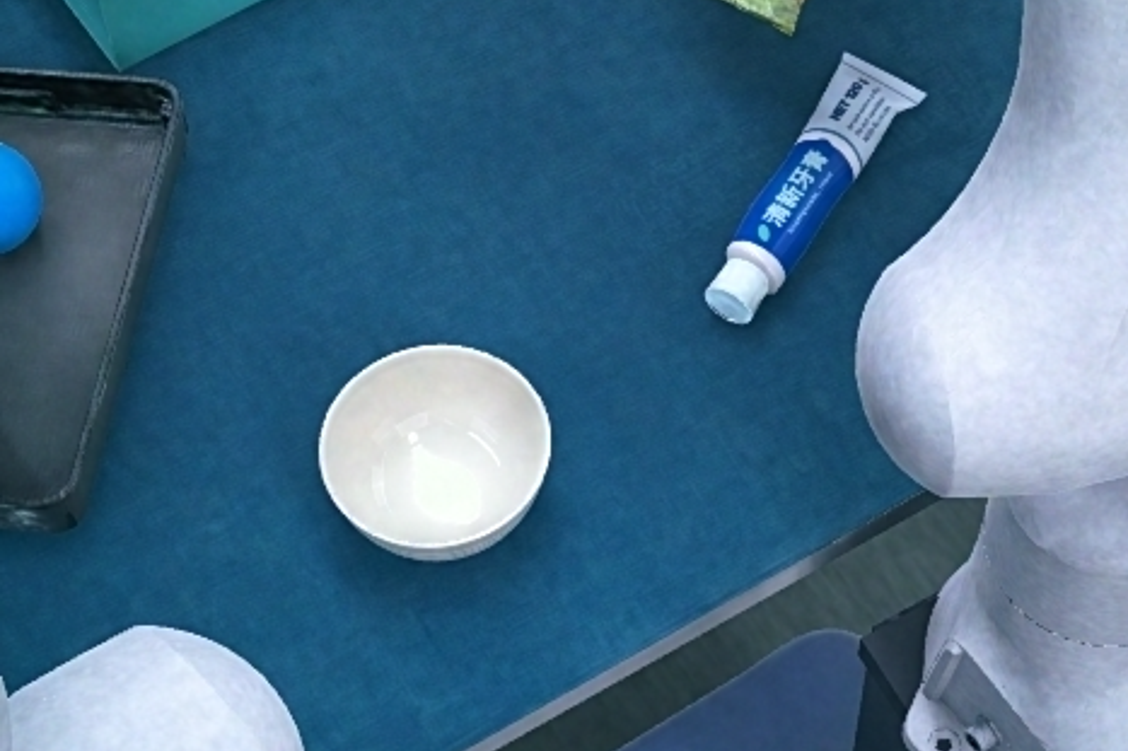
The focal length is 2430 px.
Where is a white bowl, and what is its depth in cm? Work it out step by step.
Position in the image: (416, 435)
Edges: (318, 452), (550, 452)
Size in pixels = 550 - 318 = 232 px
Physical size ≈ 11.9 cm
Distance from the camera = focal length * physical size / size in pixels = 2430 * 11.9 / 232 = 124.6 cm
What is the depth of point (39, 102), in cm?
141.5
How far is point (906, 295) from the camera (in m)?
0.921
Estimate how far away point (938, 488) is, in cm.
93.8
